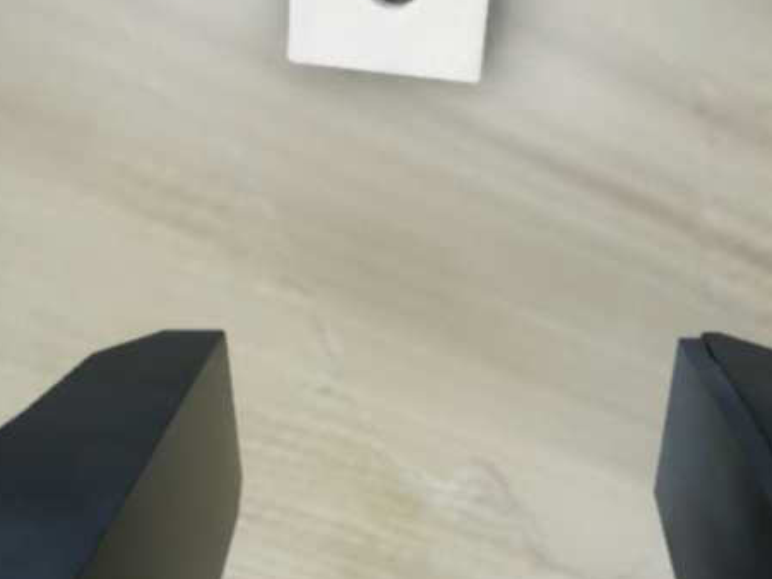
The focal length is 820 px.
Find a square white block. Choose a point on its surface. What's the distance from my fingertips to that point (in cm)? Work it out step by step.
Where the fingertips would meet: at (450, 410), depth ≈ 9.7 cm
Square white block: at (320, 7), depth ≈ 12.5 cm
Forward = object depth - fingertip depth = 12.5 - 9.7 = 2.8 cm
Right of the fingertips ≈ -2.0 cm
Down from the fingertips ≈ -5.9 cm
Total distance = √(forward² + right² + down²) = √(2.8² + (-2.0)² + (-5.9)²) = 6.8 cm
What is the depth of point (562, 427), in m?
0.175
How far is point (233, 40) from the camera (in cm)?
14.1
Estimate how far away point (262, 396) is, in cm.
17.1
